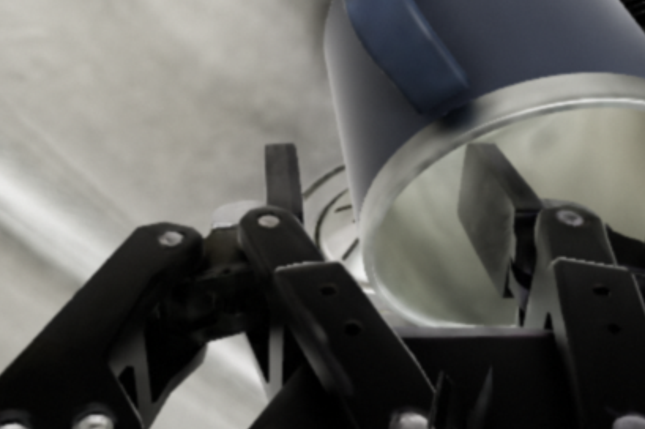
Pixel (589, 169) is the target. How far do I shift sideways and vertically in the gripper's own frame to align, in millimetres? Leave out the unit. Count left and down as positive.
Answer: (-75, 16)
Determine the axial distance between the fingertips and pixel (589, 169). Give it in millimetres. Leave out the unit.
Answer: 35
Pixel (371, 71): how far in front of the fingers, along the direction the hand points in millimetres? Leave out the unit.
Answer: 18
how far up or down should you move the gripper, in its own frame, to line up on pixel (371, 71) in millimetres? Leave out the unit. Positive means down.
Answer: -22
